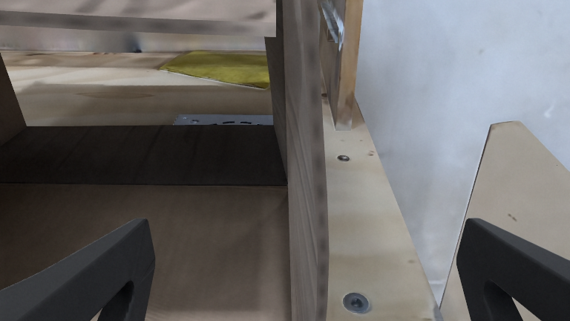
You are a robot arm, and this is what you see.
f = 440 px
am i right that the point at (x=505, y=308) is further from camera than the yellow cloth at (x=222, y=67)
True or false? false
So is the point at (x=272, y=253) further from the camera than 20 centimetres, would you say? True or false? true
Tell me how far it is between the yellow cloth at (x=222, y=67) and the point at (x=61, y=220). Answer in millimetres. 383 millimetres
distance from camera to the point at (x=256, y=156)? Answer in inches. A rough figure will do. 17 inches
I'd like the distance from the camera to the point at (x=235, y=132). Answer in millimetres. 474 millimetres
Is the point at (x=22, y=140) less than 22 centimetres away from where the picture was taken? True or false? false
